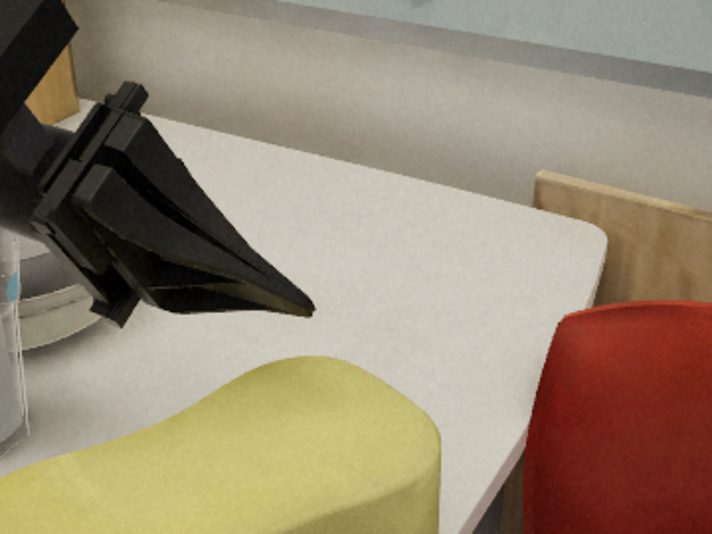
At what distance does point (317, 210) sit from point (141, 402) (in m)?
0.330

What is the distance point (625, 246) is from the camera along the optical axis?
1018 mm

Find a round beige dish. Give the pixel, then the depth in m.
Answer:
(38, 305), 0.789 m

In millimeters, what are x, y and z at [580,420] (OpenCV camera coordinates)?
(170, 116, 793)

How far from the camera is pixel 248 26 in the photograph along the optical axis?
1204 millimetres

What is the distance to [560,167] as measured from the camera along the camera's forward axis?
3.559 ft

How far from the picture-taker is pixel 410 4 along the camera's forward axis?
1054mm

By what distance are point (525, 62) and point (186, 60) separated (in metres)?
0.444

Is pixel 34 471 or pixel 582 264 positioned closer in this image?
pixel 34 471

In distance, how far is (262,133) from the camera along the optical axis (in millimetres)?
1264

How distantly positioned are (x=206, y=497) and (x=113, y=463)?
0.052 m

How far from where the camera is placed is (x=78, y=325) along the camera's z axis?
82.6 cm

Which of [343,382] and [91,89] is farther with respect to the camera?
[91,89]

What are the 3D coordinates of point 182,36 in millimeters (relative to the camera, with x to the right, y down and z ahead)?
(-208, -278, 1258)

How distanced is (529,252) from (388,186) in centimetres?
18.8

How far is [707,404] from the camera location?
0.786 m

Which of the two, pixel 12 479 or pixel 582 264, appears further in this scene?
pixel 582 264

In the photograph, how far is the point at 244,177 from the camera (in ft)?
3.643
